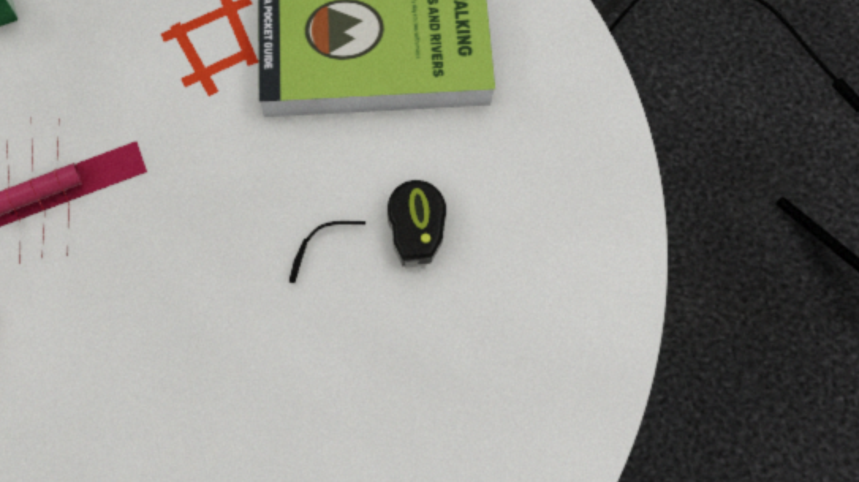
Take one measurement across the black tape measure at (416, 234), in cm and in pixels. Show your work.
True size ≈ 9.3 cm
Edge pixels: (416, 180), (416, 267)
Size in pixels = 267 - 180 = 87 px
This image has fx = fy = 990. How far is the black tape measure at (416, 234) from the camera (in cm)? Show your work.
Distance = focal length × true size / size in pixels = 990 × 9.3 / 87 = 105.8 cm
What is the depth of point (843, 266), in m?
1.79
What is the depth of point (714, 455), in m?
1.69
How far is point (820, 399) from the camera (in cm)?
171.1
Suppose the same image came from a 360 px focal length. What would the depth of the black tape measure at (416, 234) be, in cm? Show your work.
Distance = focal length × true size / size in pixels = 360 × 9.3 / 87 = 38.5 cm
